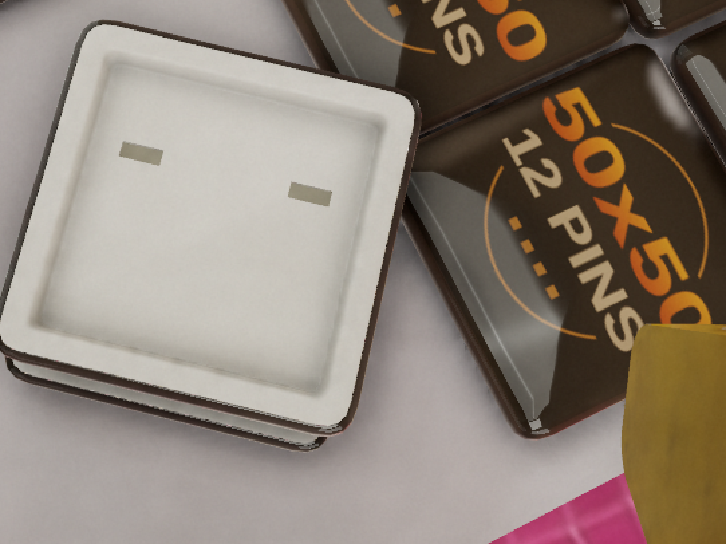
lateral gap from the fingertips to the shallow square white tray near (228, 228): 0.6 centimetres left
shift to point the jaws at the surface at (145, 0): 2.1 centimetres left, 1.9 centimetres up
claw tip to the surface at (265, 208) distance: 6.2 centimetres
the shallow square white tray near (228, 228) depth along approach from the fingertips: 6.0 centimetres
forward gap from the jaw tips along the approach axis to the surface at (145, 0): 10.4 centimetres
